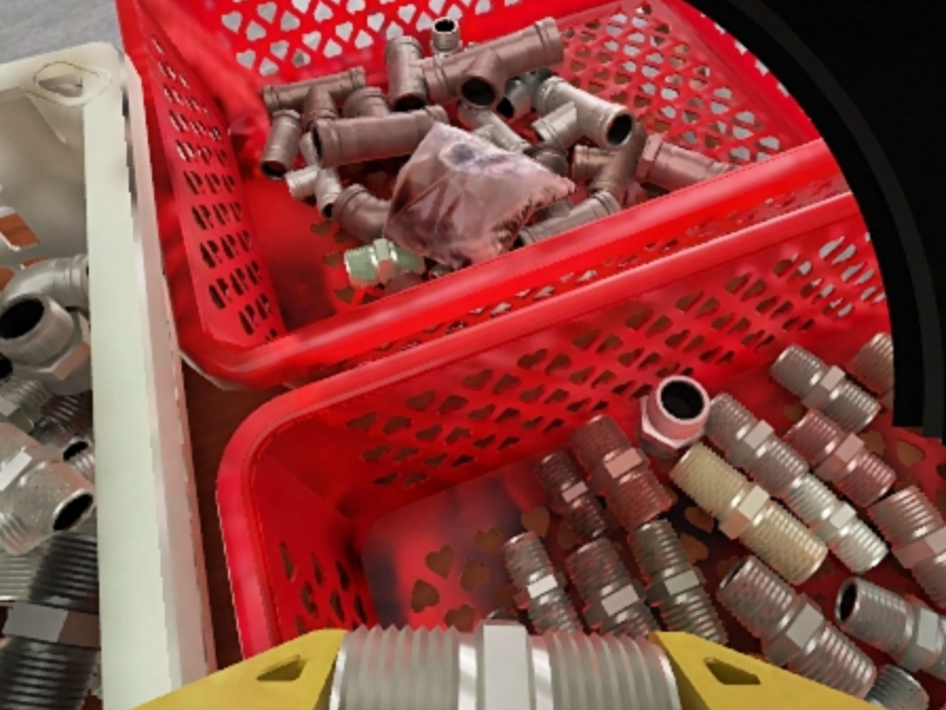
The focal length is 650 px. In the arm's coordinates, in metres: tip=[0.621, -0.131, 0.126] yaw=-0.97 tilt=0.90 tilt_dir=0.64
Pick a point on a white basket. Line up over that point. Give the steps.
White basket: pixel (68, 178)
Where the gripper would land: (490, 681)
Offset right in the picture: about -0.165 m
Offset up in the picture: about 0.171 m
Picture right, in the arm's axes = (cos(yaw), sin(yaw)) = (cos(-0.97), sin(-0.97)) = (0.565, -0.825)
Picture up, in the arm's axes = (-sin(yaw), cos(yaw)) = (0.825, 0.565)
Move = offset right * picture right + offset up * picture up = -0.165 * (0.565, -0.825) + 0.171 * (0.825, 0.565) = (0.048, 0.233) m
Target = tip + move = (0.621, -0.131) + (0.048, 0.233) = (0.669, 0.102) m
Distance to move = sqrt(0.048^2 + 0.233^2) = 0.238 m
Lined up before the move (within 0.02 m)? 0.238 >= 0.02, so no
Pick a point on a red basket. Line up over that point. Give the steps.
Red basket: pixel (284, 444)
Where the gripper would land: (490, 681)
Offset right in the picture: about -0.061 m
Offset up in the picture: about 0.058 m
Picture right, in the arm's axes = (cos(yaw), sin(yaw)) = (cos(-0.97), sin(-0.97)) = (0.565, -0.825)
Picture up, in the arm's axes = (-sin(yaw), cos(yaw)) = (0.825, 0.565)
Move = offset right * picture right + offset up * picture up = -0.061 * (0.565, -0.825) + 0.058 * (0.825, 0.565) = (0.013, 0.083) m
Target = tip + move = (0.621, -0.131) + (0.013, 0.083) = (0.634, -0.048) m
Distance to move = sqrt(0.013^2 + 0.083^2) = 0.084 m
Lined up before the move (within 0.02 m)? 0.084 >= 0.02, so no
